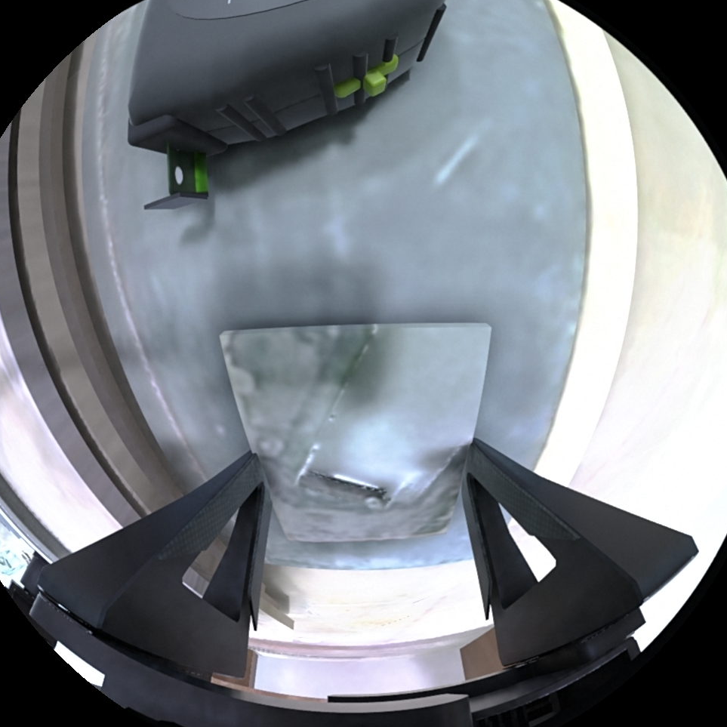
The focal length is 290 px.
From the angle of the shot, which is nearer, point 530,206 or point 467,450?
point 530,206

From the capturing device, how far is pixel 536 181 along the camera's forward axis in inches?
2.42

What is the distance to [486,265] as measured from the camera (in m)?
0.073

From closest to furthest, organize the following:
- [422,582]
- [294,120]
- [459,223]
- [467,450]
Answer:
1. [294,120]
2. [459,223]
3. [467,450]
4. [422,582]

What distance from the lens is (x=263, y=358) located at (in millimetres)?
74

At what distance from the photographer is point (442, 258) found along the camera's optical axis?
7.3 cm

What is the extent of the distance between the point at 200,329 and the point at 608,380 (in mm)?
163

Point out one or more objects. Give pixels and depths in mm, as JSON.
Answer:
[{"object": "small rectangular glossy plate", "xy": [369, 409], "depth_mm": 83}]

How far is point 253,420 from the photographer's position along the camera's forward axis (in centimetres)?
8.3

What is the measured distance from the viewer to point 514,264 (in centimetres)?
7.3

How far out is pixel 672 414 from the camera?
0.123m

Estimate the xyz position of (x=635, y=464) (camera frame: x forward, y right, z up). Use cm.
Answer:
(14.2, 20.8, -7.8)

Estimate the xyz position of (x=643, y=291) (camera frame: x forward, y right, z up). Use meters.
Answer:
(0.084, 0.126, 0.031)

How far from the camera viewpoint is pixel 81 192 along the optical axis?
0.057 meters

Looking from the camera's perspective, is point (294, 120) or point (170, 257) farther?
point (170, 257)

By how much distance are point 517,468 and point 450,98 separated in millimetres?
103

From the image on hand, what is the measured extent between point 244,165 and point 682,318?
0.705ft

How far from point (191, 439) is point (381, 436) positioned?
7.8cm
